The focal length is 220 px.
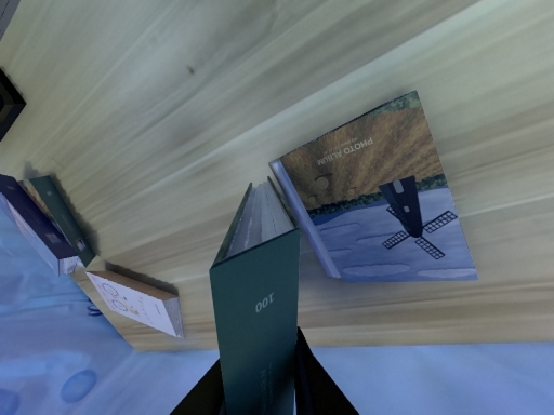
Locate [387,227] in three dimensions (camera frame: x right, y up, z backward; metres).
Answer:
(0.108, -0.020, -0.217)

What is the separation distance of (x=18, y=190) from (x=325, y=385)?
0.551 meters

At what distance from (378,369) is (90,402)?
0.593m

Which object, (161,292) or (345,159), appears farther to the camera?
(161,292)

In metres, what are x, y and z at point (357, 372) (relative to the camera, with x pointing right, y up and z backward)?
(0.112, -0.229, -0.308)

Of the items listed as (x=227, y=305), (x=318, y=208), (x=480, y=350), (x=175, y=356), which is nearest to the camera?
(x=227, y=305)

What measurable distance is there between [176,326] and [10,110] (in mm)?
461

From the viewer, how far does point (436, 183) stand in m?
0.179

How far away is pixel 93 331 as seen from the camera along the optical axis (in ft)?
1.812

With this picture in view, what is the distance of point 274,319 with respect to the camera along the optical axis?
111 mm

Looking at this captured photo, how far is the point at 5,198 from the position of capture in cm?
34.6

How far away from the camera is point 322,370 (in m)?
0.116

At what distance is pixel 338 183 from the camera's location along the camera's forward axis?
0.220 metres

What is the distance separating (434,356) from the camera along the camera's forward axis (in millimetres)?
288

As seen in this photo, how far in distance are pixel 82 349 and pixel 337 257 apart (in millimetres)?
649

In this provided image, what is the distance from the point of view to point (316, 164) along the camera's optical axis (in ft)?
0.728

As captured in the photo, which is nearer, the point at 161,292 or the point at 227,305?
the point at 227,305

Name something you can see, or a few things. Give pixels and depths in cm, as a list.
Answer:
- landscape photo album (396, 212): 20.6 cm
- purple blue photo album (55, 245): 36.8 cm
- green garden photo album (252, 324): 9.9 cm
